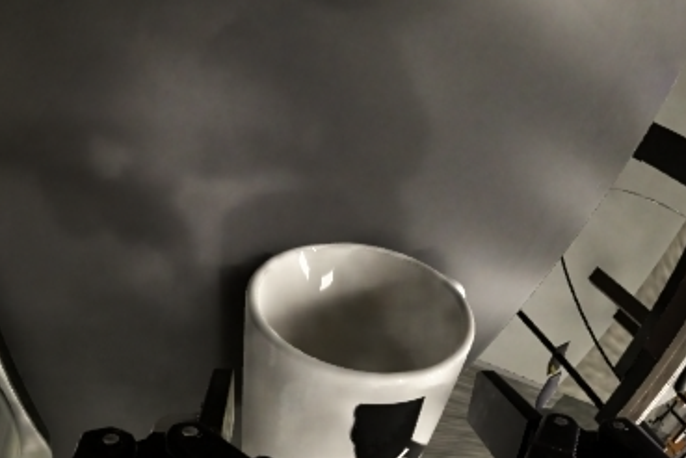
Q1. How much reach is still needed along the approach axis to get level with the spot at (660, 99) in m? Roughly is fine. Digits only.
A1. 0.08

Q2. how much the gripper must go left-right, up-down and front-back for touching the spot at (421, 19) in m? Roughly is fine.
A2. 0.03 right, 0.14 up, 0.02 forward

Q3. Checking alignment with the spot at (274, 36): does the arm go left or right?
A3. left

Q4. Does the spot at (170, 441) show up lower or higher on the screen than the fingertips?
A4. lower

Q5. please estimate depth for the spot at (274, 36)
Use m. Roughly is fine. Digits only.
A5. 0.15

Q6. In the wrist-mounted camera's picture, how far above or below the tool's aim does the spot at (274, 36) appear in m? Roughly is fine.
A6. 0.12 up

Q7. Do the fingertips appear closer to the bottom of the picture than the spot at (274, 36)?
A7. yes

